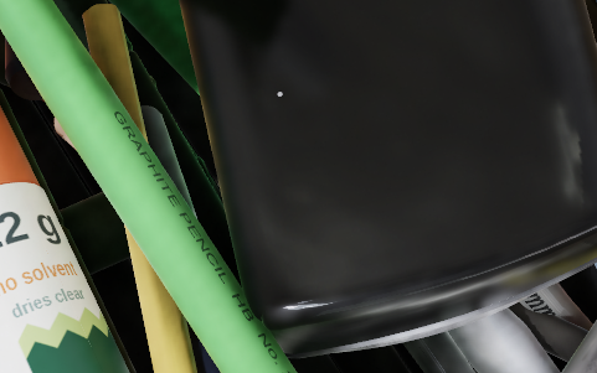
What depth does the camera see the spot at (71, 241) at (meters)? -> 0.213 meters.
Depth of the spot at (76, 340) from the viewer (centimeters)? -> 18.7 centimeters.
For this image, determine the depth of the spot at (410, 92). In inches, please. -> 7.3 inches.
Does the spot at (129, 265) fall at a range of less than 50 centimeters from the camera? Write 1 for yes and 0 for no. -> 1
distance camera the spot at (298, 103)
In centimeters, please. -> 18.7 centimeters.
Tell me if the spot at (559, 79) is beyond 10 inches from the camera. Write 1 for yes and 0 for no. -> 0
